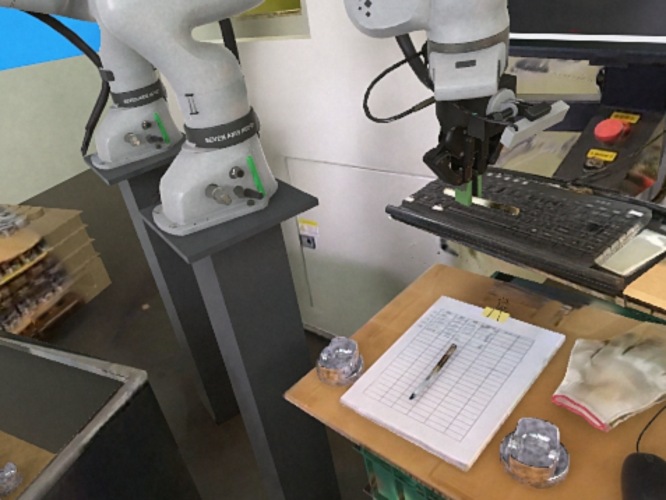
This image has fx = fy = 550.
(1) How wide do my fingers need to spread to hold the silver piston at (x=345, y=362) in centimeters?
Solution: 7.7
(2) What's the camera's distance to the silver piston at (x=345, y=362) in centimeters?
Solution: 91.9
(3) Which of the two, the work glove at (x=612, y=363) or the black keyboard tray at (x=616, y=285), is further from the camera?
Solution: work glove
